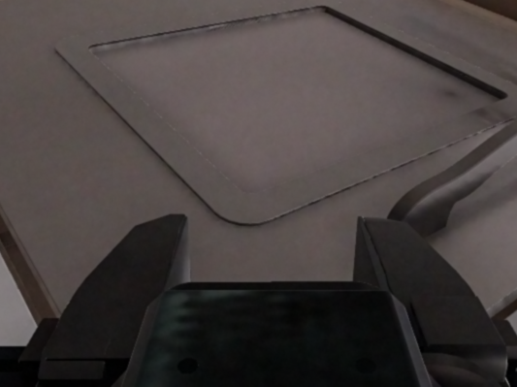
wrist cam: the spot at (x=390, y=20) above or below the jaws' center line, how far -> 1.4 centimetres up in the tool frame.
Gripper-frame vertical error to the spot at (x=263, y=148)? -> Move the gripper 1.3 centimetres down.
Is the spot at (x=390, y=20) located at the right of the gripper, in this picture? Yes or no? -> yes
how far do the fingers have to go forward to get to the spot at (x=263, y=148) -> 10.4 centimetres ahead.
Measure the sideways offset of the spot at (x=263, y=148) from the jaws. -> Roughly 0.4 centimetres left.
